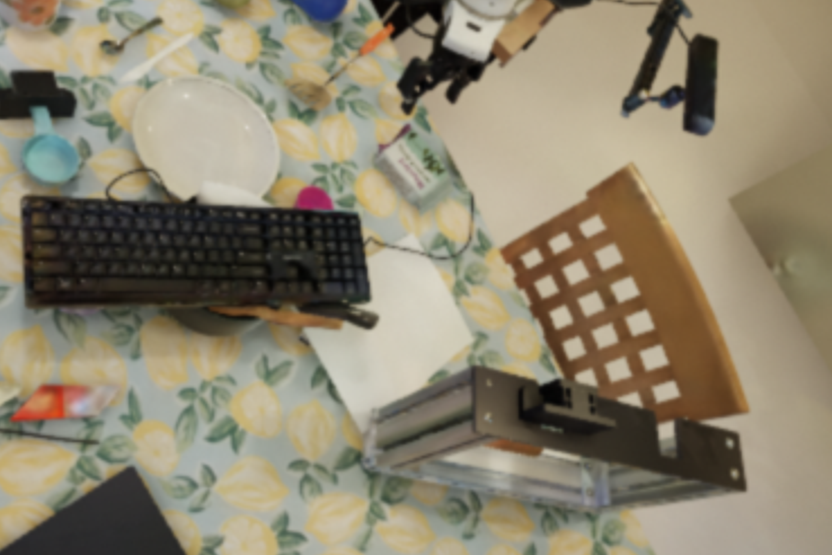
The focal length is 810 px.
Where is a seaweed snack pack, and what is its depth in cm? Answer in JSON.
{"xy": [418, 179], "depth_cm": 129.6}
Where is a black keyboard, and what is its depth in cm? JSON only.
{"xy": [282, 265], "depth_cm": 104.7}
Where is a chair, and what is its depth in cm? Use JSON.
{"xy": [668, 280], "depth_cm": 129.5}
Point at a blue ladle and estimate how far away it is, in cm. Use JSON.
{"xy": [325, 10], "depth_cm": 138.7}
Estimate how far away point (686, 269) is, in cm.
127.8
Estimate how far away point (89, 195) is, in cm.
107.1
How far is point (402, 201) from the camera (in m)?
1.316
